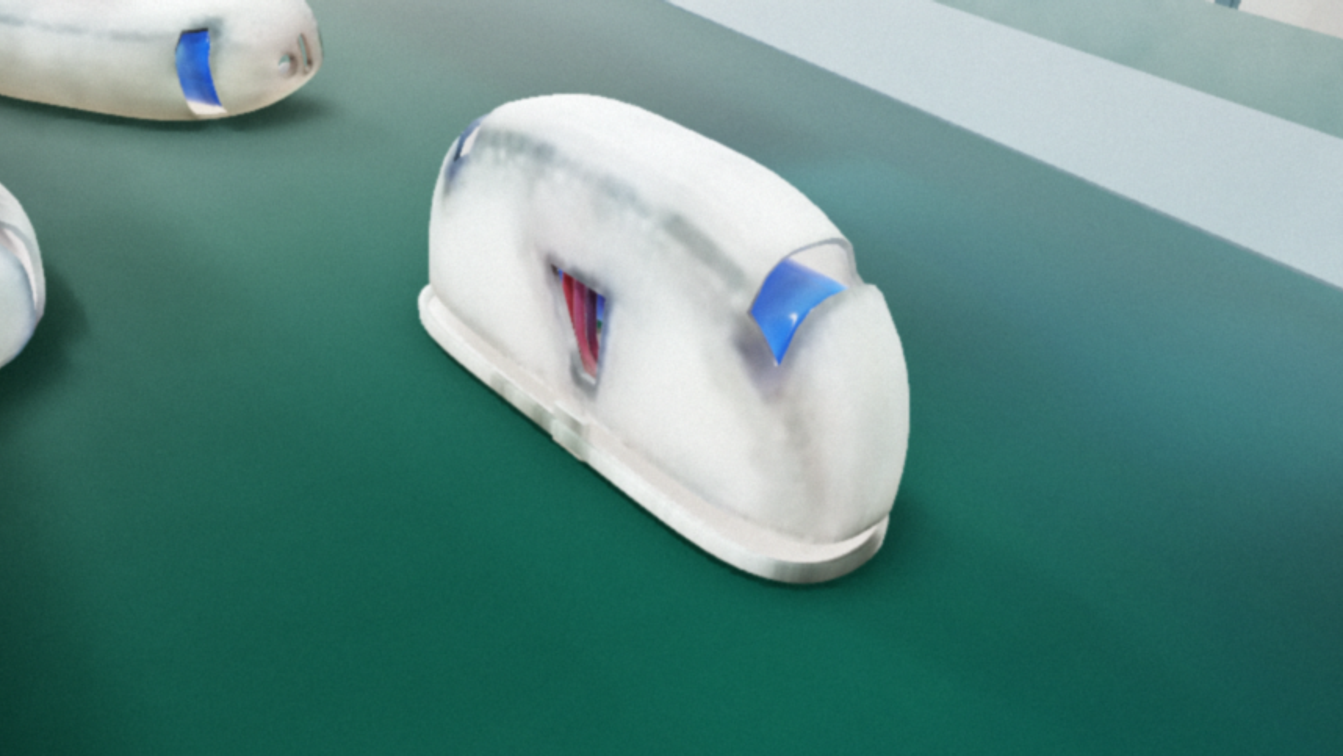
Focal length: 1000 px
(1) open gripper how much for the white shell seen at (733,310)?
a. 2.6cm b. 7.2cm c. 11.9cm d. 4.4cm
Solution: d.
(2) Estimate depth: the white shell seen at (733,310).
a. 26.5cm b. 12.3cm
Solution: b.
